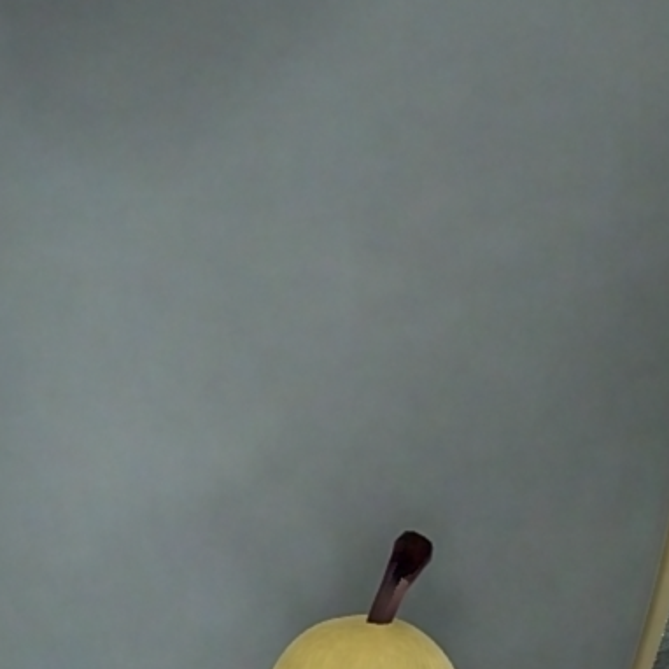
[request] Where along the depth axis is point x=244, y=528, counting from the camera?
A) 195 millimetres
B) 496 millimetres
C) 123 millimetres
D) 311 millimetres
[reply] C
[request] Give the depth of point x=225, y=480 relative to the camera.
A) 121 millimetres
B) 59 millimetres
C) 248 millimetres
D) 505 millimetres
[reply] A
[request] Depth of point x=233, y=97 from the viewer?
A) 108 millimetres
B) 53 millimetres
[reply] A
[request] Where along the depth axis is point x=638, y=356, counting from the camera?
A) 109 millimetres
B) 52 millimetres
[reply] A
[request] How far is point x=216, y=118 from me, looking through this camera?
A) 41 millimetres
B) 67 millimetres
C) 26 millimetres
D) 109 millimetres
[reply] D
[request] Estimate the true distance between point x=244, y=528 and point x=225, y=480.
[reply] 12 millimetres
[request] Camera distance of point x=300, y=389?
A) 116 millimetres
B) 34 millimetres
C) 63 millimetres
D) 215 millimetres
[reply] A
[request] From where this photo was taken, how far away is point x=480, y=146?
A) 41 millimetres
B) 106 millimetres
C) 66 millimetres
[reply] B
